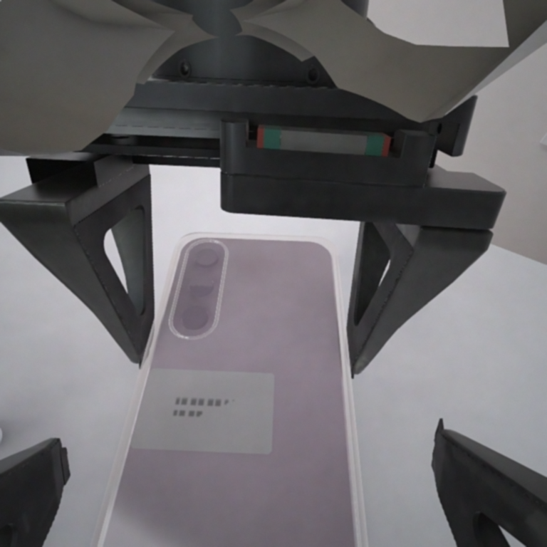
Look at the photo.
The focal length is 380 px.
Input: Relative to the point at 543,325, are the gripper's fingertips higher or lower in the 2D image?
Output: Lower
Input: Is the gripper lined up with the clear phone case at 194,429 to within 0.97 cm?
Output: No
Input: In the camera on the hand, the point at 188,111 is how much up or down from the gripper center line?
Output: 8.3 cm up
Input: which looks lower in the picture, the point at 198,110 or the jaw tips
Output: The jaw tips
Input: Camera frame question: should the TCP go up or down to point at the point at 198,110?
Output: Up
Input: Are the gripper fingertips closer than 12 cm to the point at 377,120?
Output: Yes
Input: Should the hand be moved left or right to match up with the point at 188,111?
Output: Left
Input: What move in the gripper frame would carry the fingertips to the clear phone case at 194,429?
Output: 2.0 cm left, then 1.1 cm down, then 2.5 cm forward
